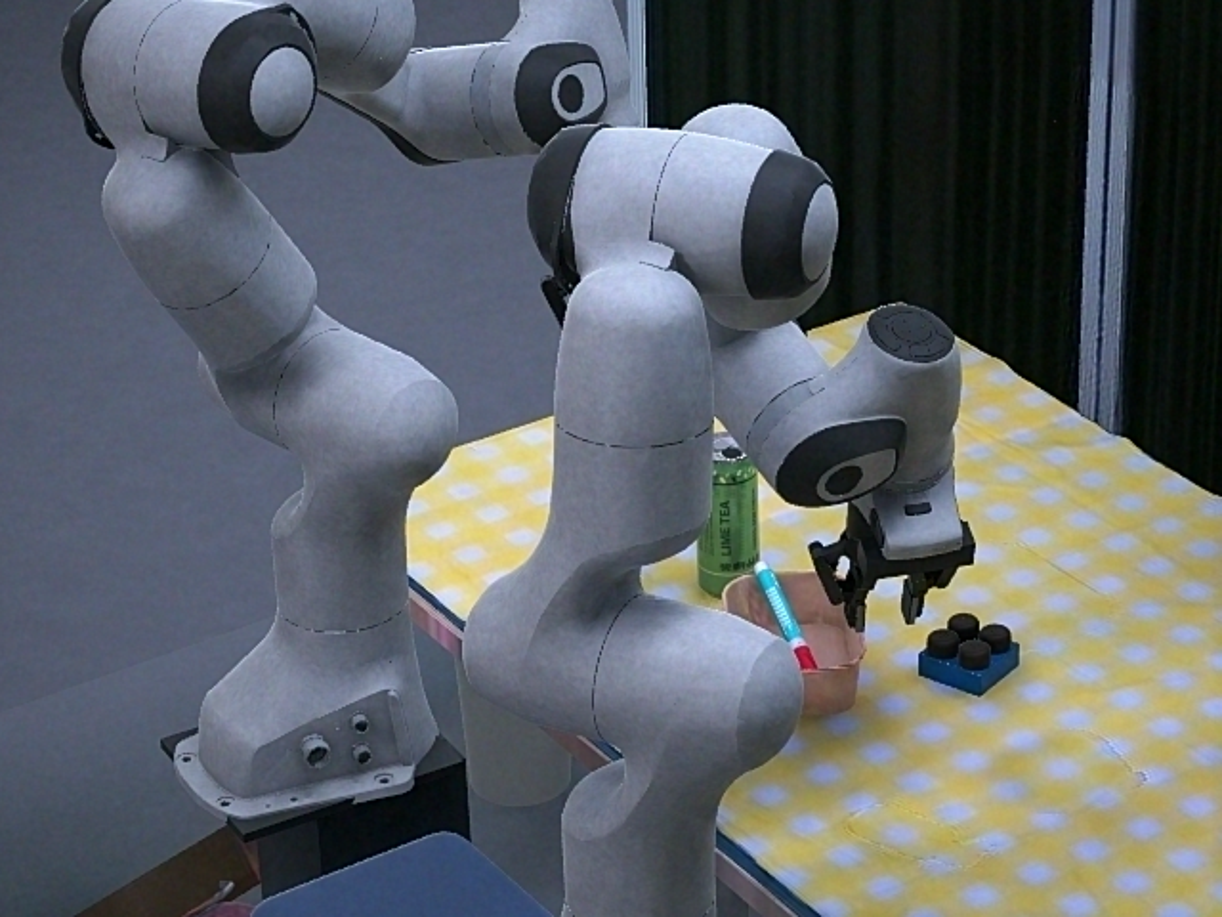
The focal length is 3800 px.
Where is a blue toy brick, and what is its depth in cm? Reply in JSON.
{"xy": [982, 667], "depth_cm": 326.0}
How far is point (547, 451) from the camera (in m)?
3.680
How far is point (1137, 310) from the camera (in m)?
4.097
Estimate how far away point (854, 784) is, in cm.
315.2
